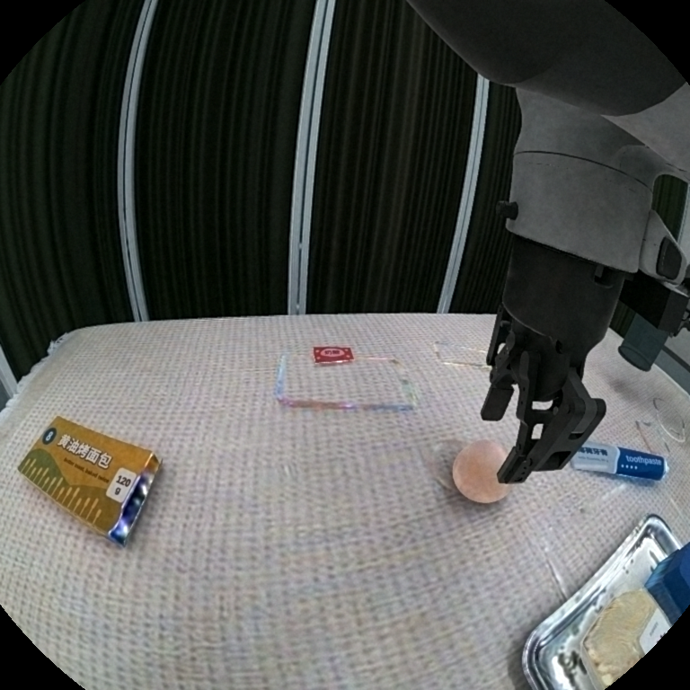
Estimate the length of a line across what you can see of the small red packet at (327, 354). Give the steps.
Real span ≈ 5.4 cm
Endpoints: (313, 354), (351, 354)
Apparent span = 351 − 313 = 38 px
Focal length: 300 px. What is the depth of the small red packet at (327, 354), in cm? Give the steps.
Depth = focal length × real span / apparent span = 300 × 5.4 / 38 = 42.6 cm
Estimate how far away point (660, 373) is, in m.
0.474
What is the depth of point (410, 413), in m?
0.333
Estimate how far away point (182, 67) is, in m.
0.437
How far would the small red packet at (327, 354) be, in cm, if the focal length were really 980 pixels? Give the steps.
Depth = focal length × real span / apparent span = 980 × 5.4 / 38 = 139.3 cm
